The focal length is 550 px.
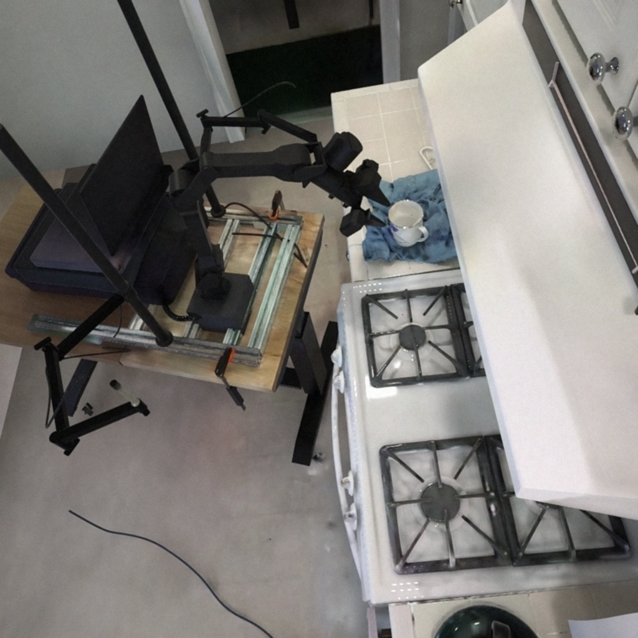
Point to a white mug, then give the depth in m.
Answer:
[413, 234], 1.427 m

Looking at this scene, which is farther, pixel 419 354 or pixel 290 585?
pixel 290 585

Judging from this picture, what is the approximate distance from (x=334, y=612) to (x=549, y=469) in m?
1.62

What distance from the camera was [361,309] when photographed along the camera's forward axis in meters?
1.42

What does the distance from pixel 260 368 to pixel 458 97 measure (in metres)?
0.90

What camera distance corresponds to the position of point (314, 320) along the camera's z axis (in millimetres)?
2494

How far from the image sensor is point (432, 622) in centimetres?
103.4

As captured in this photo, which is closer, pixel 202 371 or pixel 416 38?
pixel 202 371

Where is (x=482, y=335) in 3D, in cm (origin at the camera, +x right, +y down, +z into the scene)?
(18.3, 1.8, 61.7)

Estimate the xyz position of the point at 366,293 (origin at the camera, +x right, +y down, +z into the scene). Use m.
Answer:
(0.124, -0.066, 1.439)

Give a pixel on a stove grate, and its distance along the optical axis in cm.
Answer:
(392, 520), 113.4 cm

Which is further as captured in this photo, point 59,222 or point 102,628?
point 102,628

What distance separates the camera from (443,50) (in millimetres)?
861

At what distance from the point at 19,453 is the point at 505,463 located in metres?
2.08

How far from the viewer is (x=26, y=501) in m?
2.26

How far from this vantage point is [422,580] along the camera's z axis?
3.536ft

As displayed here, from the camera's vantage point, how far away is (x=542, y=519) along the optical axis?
44.53 inches

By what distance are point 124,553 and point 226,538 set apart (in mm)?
399

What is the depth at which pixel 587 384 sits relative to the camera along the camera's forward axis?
53.9 centimetres
